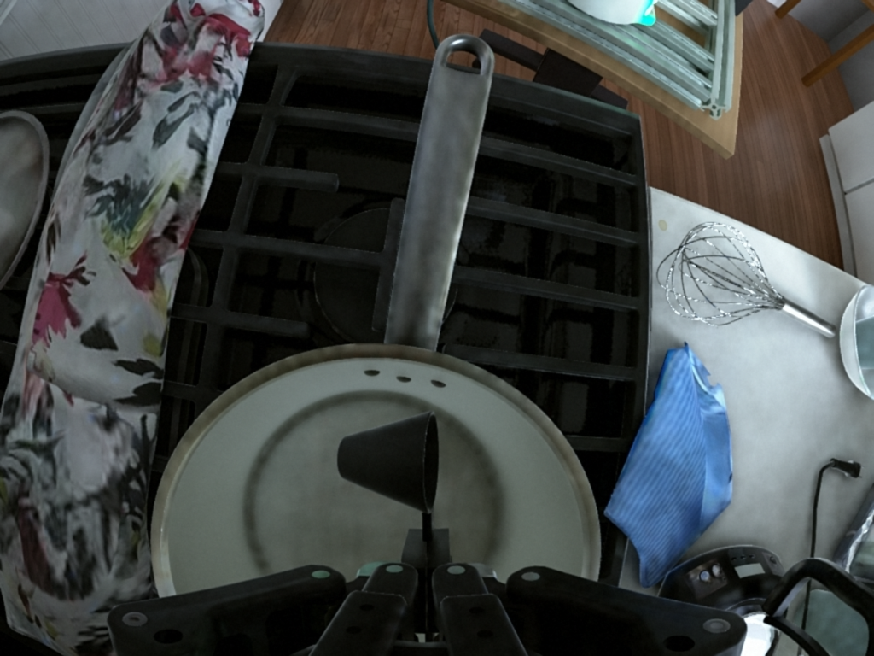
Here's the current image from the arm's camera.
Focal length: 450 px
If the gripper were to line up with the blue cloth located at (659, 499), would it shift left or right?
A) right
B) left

A

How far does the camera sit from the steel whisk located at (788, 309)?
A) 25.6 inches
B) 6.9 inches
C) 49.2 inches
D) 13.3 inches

D

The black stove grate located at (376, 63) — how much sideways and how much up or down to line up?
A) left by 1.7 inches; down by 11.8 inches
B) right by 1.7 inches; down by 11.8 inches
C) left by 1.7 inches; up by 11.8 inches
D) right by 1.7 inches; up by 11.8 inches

C

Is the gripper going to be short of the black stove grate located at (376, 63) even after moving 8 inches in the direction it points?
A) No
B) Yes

A

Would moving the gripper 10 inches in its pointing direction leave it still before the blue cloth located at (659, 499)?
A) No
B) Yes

A

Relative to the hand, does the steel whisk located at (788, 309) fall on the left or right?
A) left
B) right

B

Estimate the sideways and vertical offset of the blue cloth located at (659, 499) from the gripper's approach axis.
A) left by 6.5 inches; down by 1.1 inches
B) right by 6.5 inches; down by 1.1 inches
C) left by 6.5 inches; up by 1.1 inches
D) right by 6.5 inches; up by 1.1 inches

B

